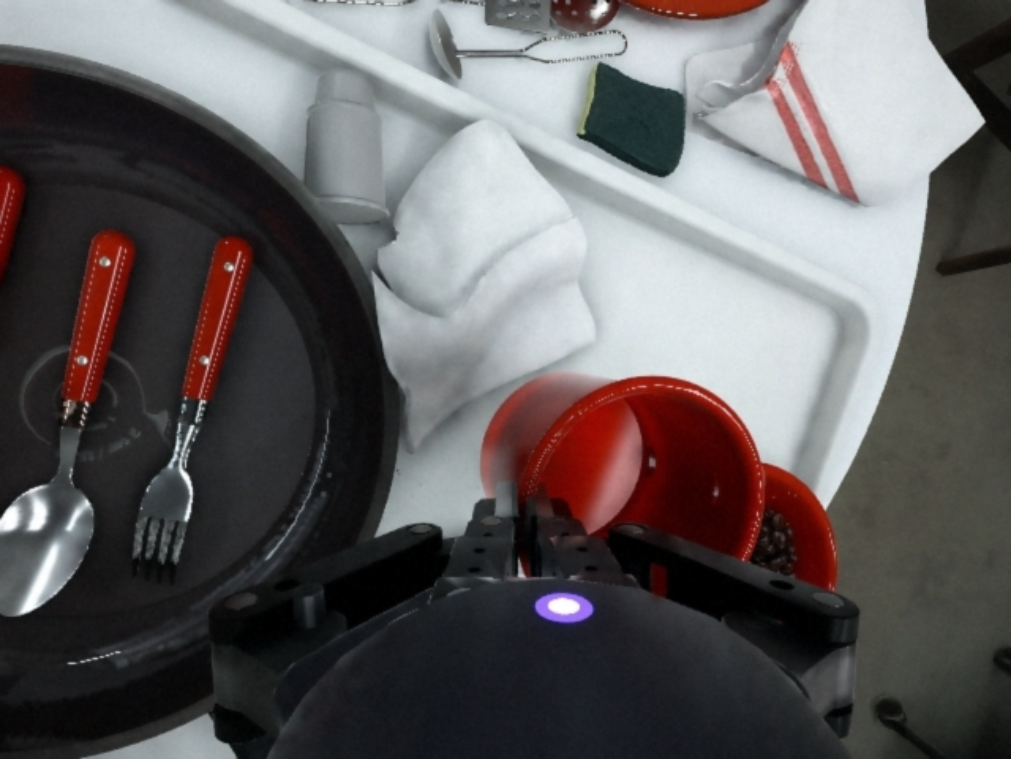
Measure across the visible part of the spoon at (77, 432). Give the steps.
Physical size ≈ 17.7 cm
Edges: (17, 616), (131, 270)
Size in the image = sqrt((131 - 17)^2 + (616 - 270)^2) = 364 px
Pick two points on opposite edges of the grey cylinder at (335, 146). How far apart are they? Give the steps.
Physical size ≈ 3.9 cm
Edges: (304, 149), (382, 144)
Size in the image = sqrt((382 - 304)^2 + (149 - 144)^2) = 78 px
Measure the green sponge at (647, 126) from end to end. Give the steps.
Physical size ≈ 6.8 cm
Edges: (586, 103), (683, 140)
Size in the image = sqrt((683 - 586)^2 + (140 - 103)^2) = 104 px
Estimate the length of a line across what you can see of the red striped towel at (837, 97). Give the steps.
Physical size ≈ 13.5 cm
Edges: (753, 156), (927, 36)
Size in the image = sqrt((927 - 753)^2 + (156 - 36)^2) = 211 px
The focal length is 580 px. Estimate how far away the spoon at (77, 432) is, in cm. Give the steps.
Distance from the camera = focal length * physical size / size in the image = 580 * 17.7 / 364 = 28.2 cm
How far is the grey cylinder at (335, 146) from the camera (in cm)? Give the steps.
Distance from the camera = focal length * physical size / size in the image = 580 * 3.9 / 78 = 29.0 cm
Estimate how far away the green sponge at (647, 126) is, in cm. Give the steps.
Distance from the camera = focal length * physical size / size in the image = 580 * 6.8 / 104 = 37.9 cm
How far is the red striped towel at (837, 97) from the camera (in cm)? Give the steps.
Distance from the camera = focal length * physical size / size in the image = 580 * 13.5 / 211 = 37.1 cm
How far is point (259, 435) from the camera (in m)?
0.32
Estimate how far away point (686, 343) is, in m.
0.40
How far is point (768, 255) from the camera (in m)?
0.38
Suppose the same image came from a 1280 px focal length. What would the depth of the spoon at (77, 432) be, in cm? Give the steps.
Distance from the camera = focal length * physical size / size in the image = 1280 * 17.7 / 364 = 62.2 cm
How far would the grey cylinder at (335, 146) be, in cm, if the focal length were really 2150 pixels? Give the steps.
Distance from the camera = focal length * physical size / size in the image = 2150 * 3.9 / 78 = 107.5 cm
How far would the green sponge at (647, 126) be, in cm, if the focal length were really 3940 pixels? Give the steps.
Distance from the camera = focal length * physical size / size in the image = 3940 * 6.8 / 104 = 257.6 cm
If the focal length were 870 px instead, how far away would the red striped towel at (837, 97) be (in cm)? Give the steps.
Distance from the camera = focal length * physical size / size in the image = 870 * 13.5 / 211 = 55.7 cm
